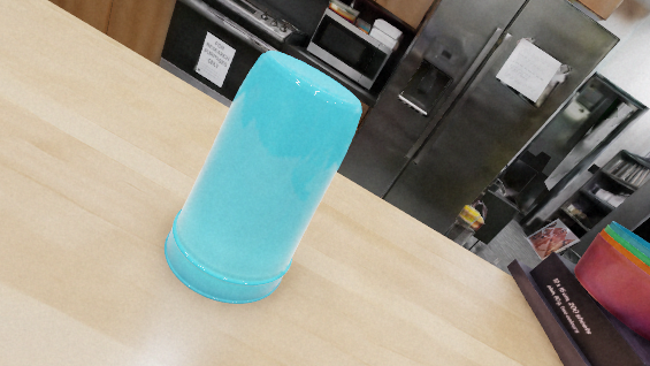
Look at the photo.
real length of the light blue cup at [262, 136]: 12.7 cm
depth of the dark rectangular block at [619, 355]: 27.7 cm
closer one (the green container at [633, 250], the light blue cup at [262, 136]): The light blue cup
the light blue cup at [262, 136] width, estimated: 5.9 cm
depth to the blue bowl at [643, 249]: 29.3 cm
